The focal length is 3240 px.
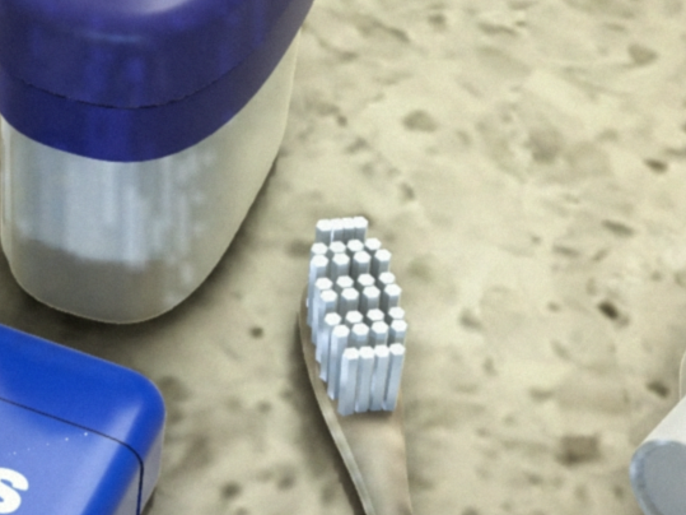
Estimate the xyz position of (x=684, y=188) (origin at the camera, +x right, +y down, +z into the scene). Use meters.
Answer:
(0.046, -0.009, 0.434)

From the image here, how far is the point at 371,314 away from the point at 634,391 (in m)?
0.039

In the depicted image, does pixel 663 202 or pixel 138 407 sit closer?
pixel 138 407

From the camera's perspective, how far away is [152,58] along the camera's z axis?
36.8 centimetres

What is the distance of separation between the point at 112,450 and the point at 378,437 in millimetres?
36

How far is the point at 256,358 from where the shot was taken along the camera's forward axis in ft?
1.335

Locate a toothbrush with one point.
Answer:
[335, 300]

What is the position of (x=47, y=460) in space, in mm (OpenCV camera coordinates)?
(-34, 23, 371)

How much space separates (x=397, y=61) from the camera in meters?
0.445

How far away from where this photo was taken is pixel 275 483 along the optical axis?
39.4 centimetres

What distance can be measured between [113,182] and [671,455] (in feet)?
0.240

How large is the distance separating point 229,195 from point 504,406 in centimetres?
4.3

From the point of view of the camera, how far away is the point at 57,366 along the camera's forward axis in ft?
1.251

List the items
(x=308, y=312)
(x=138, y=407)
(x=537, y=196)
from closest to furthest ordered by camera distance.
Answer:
(x=138, y=407), (x=308, y=312), (x=537, y=196)

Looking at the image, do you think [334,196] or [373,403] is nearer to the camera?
[373,403]

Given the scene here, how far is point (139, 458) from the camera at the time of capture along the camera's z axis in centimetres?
37.5

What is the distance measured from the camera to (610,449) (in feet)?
1.319

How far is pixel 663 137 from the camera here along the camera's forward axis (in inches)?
17.33
